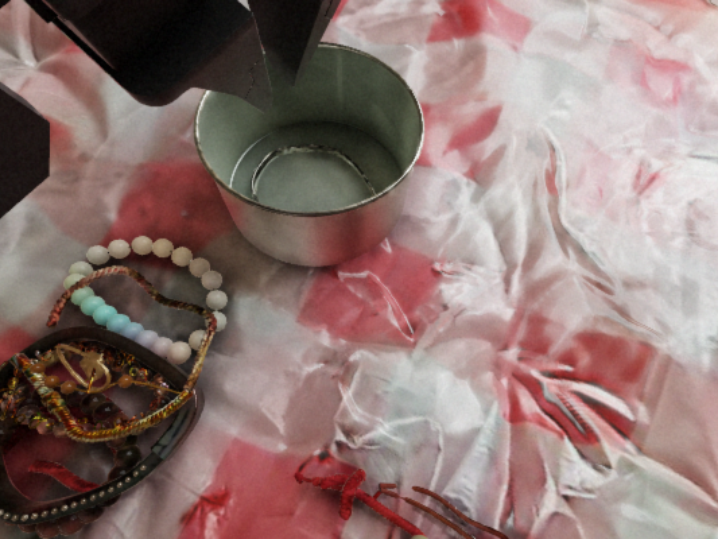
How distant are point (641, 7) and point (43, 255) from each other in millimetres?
440

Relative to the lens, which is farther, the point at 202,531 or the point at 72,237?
the point at 72,237

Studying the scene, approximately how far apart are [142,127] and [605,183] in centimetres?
27.7

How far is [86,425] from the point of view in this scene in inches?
6.33

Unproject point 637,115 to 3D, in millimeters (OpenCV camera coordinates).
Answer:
(185, -102, 255)

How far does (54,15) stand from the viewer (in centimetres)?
7.5

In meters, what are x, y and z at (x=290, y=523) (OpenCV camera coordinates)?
(-0.027, 0.100, 0.158)

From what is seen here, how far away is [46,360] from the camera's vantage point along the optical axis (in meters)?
0.171

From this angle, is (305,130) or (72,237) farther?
(305,130)

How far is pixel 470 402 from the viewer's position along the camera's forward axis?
18.1 cm

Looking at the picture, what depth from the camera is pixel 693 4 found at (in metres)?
0.307

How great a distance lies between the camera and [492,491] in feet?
0.542

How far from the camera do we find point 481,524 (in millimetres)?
156

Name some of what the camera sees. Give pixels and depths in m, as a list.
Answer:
- black studded bracelet (165, 449): 0.159 m
- brown bead bracelet (132, 456): 0.160 m
- silver bangle (264, 159): 0.222 m
- beaded bracelet (213, 279): 0.189 m

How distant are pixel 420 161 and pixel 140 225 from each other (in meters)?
0.158

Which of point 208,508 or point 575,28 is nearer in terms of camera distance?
point 208,508

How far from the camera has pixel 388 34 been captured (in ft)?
0.916

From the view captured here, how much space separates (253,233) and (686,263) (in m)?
0.231
